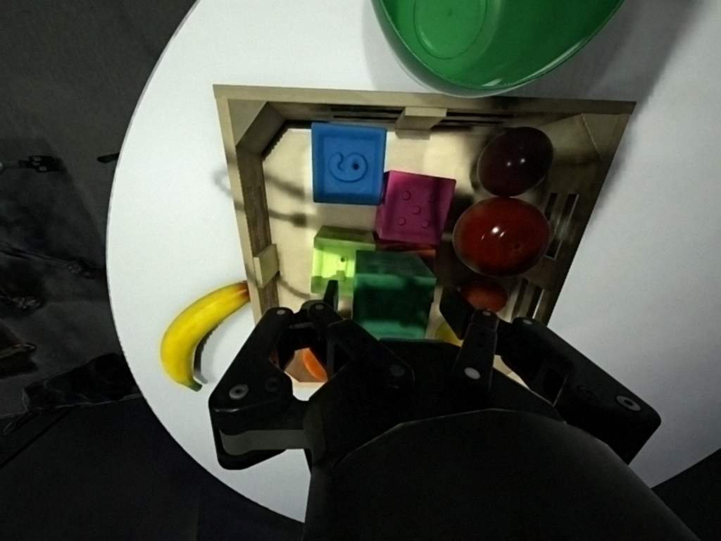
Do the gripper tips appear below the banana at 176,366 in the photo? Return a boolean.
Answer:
False.
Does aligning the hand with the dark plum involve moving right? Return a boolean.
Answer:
True
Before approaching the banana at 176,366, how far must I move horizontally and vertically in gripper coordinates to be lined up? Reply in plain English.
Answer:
Aligning the claw with the banana at 176,366 in the gripper's frame takes 24.2 cm left and 12.8 cm down.
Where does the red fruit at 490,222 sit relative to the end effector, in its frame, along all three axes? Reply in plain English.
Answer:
8.5 cm right, 4.7 cm up and 2.5 cm forward in the gripper frame.
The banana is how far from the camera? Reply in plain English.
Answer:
I'd estimate 26.8 cm.
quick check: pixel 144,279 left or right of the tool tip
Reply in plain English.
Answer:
Left, as far as I can tell.
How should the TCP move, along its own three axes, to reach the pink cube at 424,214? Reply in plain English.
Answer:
Move the gripper 3.3 cm right, 5.2 cm up and 3.2 cm forward.
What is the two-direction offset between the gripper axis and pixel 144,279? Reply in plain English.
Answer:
In the tool frame, pointing the fingers straight at pixel 144,279 calls for a shift of 27.1 cm left and 2.8 cm down.
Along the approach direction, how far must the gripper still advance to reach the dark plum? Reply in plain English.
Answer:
The dark plum is 3.0 cm ahead.
